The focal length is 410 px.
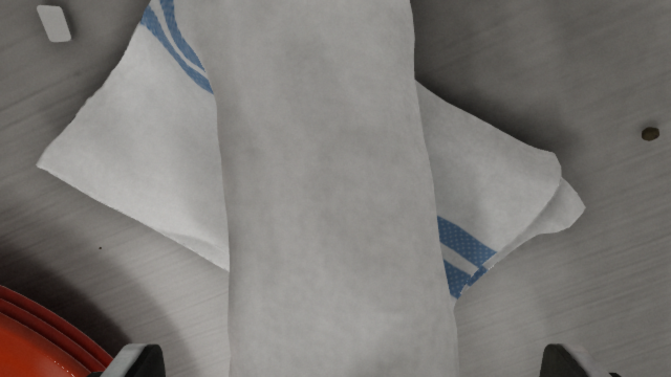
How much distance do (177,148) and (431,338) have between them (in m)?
0.117

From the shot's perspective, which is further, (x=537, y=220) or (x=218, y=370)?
(x=218, y=370)

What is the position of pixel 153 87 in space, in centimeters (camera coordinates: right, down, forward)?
(-6.8, -3.8, 15.4)

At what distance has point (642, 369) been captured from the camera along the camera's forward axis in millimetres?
208

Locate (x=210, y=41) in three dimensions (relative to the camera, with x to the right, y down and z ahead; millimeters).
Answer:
(-32, -38, 105)

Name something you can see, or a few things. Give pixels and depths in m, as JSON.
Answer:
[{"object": "red plate", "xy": [64, 341], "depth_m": 0.173}]

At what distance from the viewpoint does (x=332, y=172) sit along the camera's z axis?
100 millimetres

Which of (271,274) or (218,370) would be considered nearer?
(271,274)

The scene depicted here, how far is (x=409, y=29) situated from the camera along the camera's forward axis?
126 mm

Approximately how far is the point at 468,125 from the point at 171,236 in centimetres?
13.2

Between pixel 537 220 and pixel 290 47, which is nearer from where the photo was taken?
pixel 290 47

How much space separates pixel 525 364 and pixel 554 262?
5.8cm

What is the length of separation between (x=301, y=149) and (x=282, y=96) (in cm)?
1.4

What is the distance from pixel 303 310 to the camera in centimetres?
8.9

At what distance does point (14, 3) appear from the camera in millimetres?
158

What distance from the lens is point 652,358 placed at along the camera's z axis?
206 mm

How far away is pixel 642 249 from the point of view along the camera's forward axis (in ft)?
0.616

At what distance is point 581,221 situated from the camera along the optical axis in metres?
0.184
